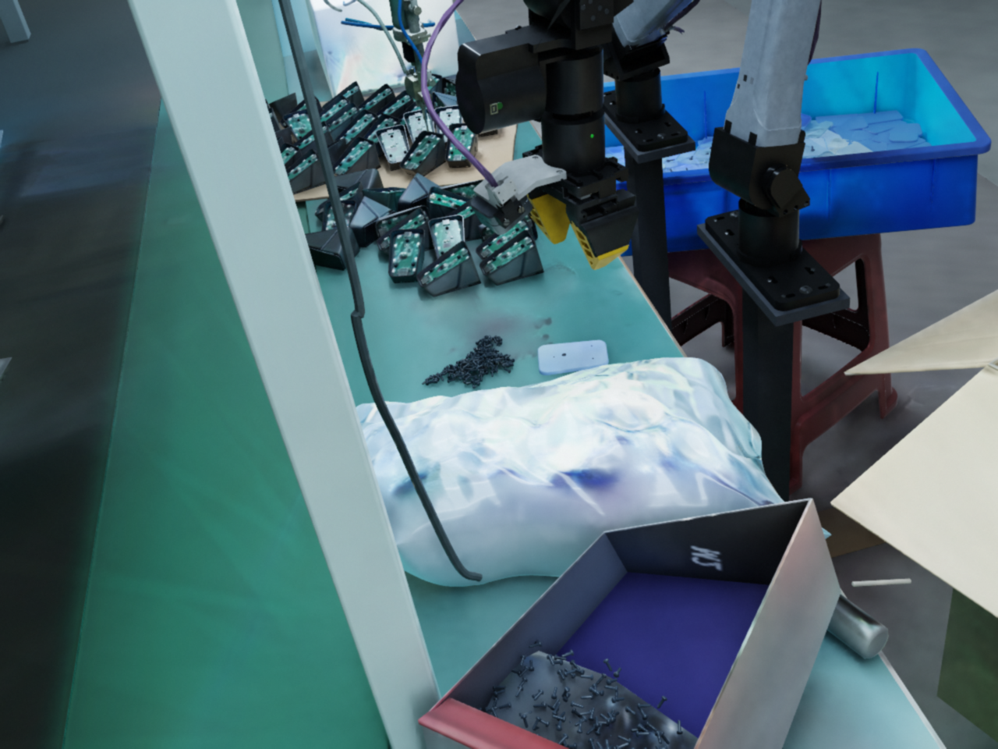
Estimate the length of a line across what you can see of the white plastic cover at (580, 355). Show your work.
True size ≈ 7.1 cm
Endpoints: (538, 361), (607, 352)
Size in the image = √((607 - 538)² + (361 - 352)²) = 70 px
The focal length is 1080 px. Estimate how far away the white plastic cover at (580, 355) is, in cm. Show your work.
Distance from the camera = focal length × true size / size in the image = 1080 × 7.1 / 70 = 109.5 cm
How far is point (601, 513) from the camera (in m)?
0.79
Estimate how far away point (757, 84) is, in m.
1.03
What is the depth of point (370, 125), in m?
1.58
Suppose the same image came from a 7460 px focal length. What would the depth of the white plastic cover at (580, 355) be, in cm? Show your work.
Distance from the camera = focal length × true size / size in the image = 7460 × 7.1 / 70 = 756.7 cm
